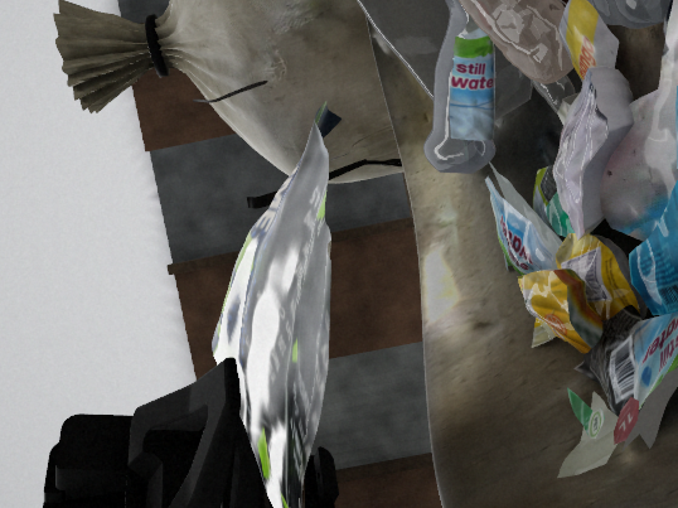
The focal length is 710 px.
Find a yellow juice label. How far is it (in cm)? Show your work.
Pixel: (566, 309)
Endpoints: (553, 268), (568, 342)
Apparent span = √((568 - 553)² + (342 - 268)²) = 76 px
True span ≈ 4.2 cm
Distance from the camera = focal length · true span / apparent span = 710 · 4.2 / 76 = 39.2 cm
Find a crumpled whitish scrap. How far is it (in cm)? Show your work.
Pixel: (585, 164)
Endpoints: (568, 219), (616, 69)
Apparent span = √((616 - 568)² + (219 - 69)²) = 157 px
True span ≈ 8.4 cm
Distance from the camera = focal length · true span / apparent span = 710 · 8.4 / 157 = 38.0 cm
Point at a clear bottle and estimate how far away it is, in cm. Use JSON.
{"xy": [512, 8], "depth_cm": 41.9}
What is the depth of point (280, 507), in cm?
14.7
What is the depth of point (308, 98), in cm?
70.3
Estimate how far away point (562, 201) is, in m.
0.40
